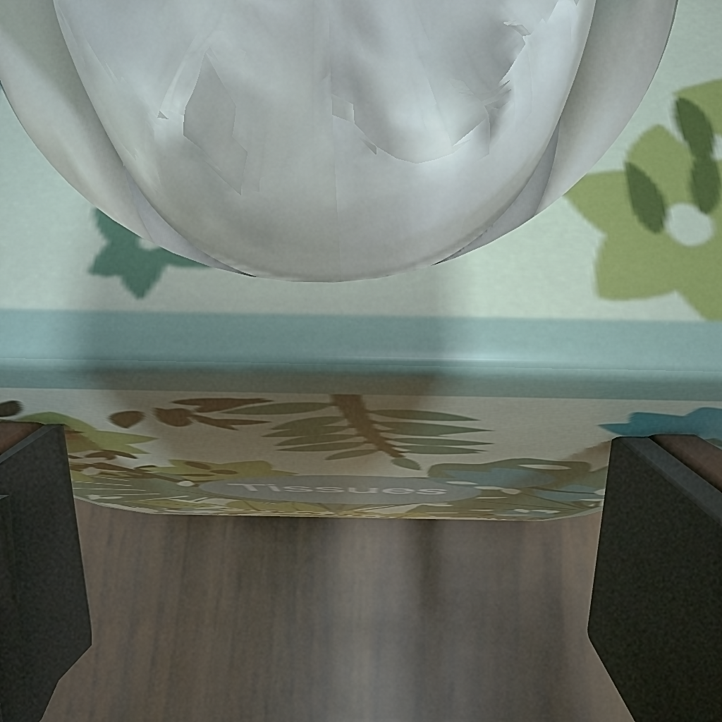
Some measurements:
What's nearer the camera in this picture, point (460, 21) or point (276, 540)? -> point (460, 21)
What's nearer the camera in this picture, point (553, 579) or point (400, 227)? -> point (400, 227)
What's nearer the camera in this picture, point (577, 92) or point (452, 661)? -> point (577, 92)
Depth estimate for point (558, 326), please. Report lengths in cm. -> roughly 4.2 cm
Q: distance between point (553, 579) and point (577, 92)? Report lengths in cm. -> roughly 13.8 cm
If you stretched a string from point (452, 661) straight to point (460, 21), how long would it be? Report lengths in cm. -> roughly 15.6 cm
